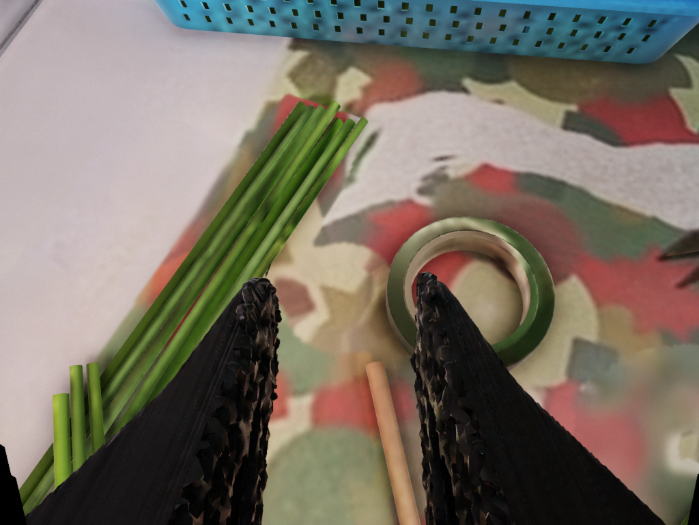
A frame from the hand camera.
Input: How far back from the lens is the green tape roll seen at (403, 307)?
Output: 0.233 m
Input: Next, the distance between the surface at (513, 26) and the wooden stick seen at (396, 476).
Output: 0.190 m
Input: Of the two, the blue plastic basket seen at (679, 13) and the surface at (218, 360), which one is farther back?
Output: the blue plastic basket seen at (679, 13)
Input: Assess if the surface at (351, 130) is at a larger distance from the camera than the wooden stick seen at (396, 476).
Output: yes
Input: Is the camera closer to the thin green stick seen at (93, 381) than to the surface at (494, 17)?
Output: yes
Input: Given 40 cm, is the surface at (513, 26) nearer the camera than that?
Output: yes
